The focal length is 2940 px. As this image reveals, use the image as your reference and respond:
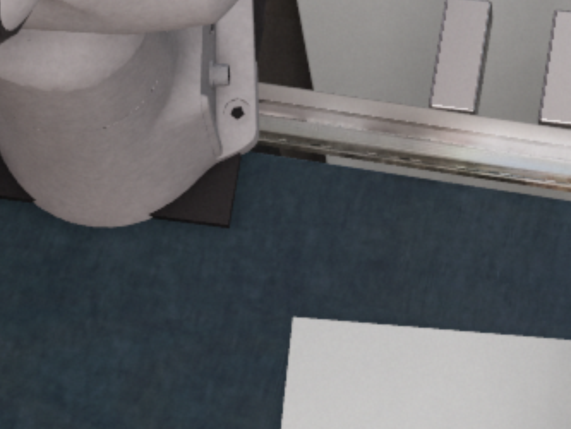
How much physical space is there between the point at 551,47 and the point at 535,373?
0.224m

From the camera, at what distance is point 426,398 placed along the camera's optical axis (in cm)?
177.2

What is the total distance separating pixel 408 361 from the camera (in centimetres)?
178.0

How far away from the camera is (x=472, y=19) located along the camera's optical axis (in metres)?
1.875

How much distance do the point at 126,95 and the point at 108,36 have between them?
0.197 feet

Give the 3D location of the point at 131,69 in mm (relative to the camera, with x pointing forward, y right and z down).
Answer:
(1640, -86, -80)

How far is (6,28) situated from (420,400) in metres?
0.649

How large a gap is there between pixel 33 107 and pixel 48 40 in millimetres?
61

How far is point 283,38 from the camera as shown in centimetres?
263.4

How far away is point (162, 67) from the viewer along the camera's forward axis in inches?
66.68

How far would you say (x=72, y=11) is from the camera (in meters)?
1.476

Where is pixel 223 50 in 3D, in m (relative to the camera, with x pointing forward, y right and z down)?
(1.835, -0.038, -0.102)

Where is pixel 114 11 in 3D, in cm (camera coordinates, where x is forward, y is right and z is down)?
(147.6, -8.6, -10.2)

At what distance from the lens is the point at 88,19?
58.54 inches

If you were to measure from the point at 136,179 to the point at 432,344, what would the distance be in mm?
205

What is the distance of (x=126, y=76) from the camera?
5.385 feet

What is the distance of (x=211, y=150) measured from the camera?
180.0cm
